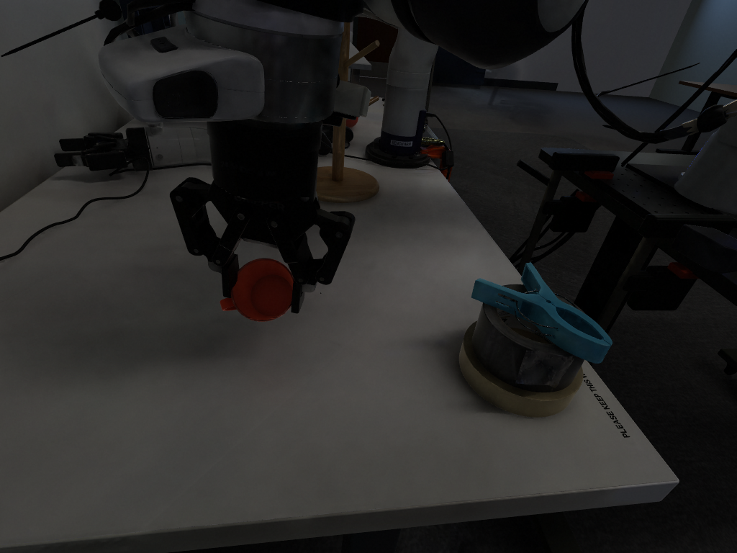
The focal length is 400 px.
Question: Give the depth of the red-orange cup @ (263, 278) relative to the camera. [mm] Return JSON.
Answer: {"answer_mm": 403}

Question: Estimate the true distance between the blue clamp peg @ (545, 302) and the point at (500, 353). [mm] Return JSON.
Answer: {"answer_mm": 61}

Question: Depth to the grey duct tape roll @ (522, 371), please. [mm] Return JSON.
Answer: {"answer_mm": 338}

